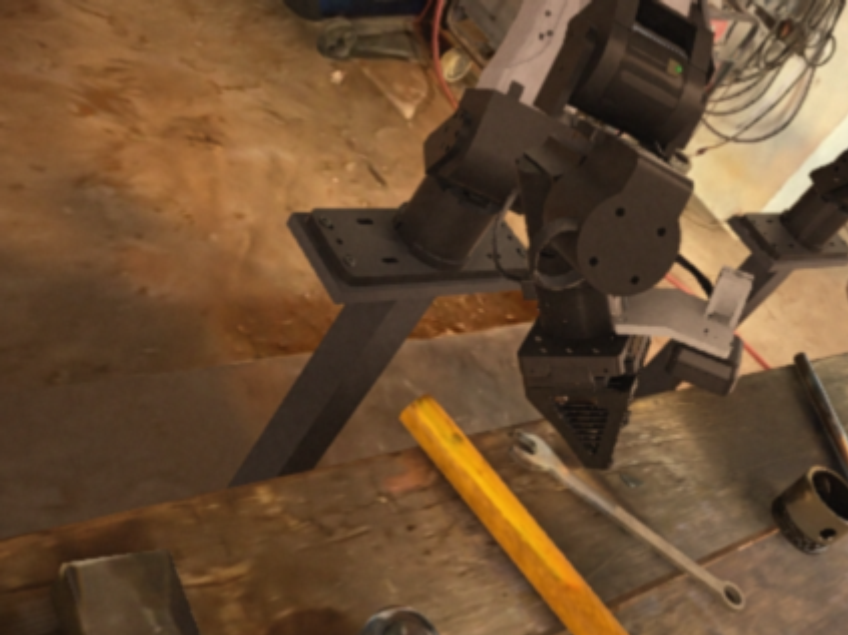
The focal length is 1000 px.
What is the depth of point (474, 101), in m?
0.699
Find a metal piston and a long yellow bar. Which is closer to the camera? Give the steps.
Metal piston: pixel (814, 527), depth ≈ 77.6 cm
Long yellow bar: pixel (530, 537), depth ≈ 60.3 cm
Compare the depths: 60.3 < 77.6
Closer: long yellow bar
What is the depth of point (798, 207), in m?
1.210
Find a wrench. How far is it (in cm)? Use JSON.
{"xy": [706, 579], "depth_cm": 69.6}
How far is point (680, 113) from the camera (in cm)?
56.4
